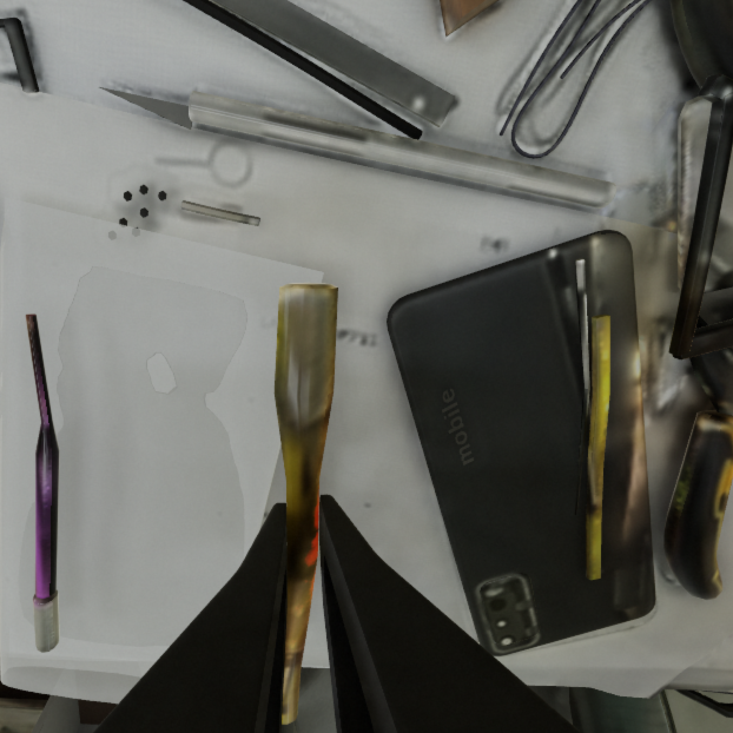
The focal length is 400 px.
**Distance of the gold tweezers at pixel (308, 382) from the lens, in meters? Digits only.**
0.088

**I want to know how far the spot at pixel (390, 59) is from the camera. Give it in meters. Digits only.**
0.107

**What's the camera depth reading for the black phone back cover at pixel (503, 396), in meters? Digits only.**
0.145

